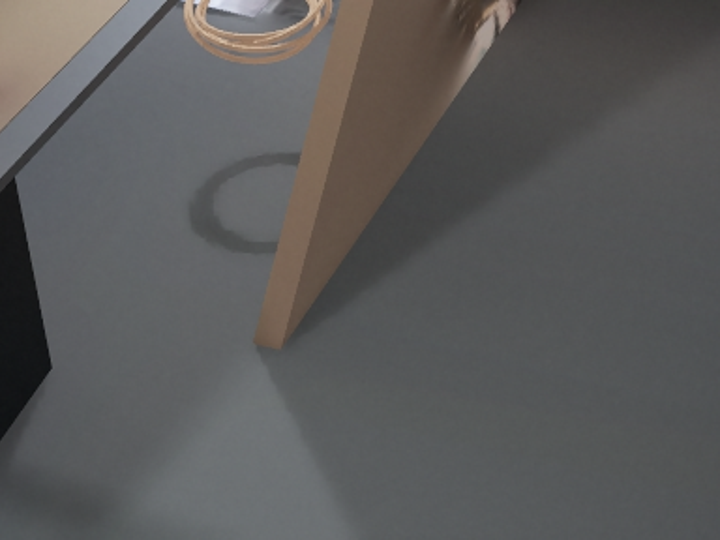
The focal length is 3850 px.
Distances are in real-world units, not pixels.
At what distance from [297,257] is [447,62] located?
1.376ft

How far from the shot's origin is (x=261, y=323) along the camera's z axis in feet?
14.84

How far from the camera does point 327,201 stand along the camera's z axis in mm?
4394

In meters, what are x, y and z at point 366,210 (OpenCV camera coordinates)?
(0.008, -0.071, 4.657)

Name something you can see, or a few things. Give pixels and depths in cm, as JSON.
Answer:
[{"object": "long wooden board", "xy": [404, 59], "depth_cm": 444.5}]

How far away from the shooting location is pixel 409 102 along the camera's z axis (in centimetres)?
460.2

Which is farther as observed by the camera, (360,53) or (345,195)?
(345,195)

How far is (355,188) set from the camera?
4521 mm

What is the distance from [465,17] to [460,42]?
4.8cm

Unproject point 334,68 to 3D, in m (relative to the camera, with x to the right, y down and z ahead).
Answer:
(-0.028, -0.221, 4.215)

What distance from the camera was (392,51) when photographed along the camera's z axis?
4.36 meters

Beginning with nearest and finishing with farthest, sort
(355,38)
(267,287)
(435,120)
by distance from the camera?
(355,38)
(267,287)
(435,120)

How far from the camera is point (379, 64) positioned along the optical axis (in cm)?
432.3

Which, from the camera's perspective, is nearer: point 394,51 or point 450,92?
point 394,51

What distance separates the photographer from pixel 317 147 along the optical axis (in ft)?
14.11

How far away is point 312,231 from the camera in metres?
4.39

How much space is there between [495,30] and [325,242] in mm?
572

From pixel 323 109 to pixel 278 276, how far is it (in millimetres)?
276
